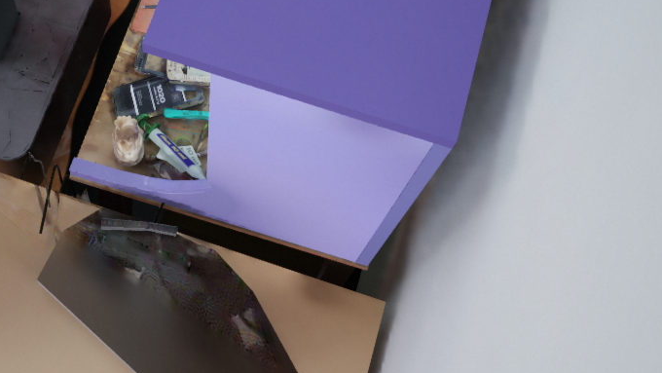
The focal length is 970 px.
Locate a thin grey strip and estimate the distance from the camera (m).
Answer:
(163, 228), 1.343 m

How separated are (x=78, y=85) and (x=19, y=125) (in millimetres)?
235

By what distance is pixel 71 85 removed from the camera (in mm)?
2027

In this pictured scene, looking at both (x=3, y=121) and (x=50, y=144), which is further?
(x=50, y=144)

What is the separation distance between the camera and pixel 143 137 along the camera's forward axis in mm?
1411

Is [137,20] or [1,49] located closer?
[137,20]

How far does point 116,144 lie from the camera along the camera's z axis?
1.356m

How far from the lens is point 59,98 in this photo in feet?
6.455

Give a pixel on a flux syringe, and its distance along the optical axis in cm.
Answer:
(196,173), 140.3 cm

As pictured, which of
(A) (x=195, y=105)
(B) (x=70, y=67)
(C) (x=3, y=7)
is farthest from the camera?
(B) (x=70, y=67)

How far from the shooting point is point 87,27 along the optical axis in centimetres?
200.9

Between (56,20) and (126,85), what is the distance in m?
0.609

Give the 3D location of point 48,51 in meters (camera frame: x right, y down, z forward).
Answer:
(-0.567, -0.271, 1.939)

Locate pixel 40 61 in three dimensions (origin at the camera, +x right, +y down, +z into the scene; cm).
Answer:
(-58.0, -24.8, 192.9)

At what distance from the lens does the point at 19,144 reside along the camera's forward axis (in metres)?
1.867

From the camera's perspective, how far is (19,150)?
73.36 inches

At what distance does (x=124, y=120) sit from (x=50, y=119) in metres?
0.668

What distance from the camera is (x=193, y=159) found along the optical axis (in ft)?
4.680

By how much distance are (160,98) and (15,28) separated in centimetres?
65.8

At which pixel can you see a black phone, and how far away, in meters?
[156,93], 1.447 meters
